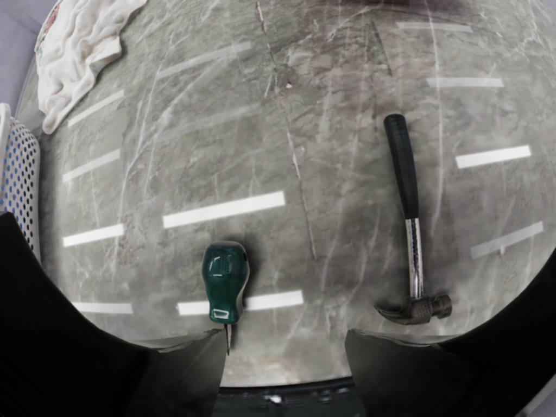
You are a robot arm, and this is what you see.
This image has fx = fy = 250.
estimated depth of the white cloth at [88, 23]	20.9 cm
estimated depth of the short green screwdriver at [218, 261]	16.2 cm
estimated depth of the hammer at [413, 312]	15.7 cm
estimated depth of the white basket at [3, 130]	16.1 cm
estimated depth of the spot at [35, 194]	23.2 cm
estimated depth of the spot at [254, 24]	22.0 cm
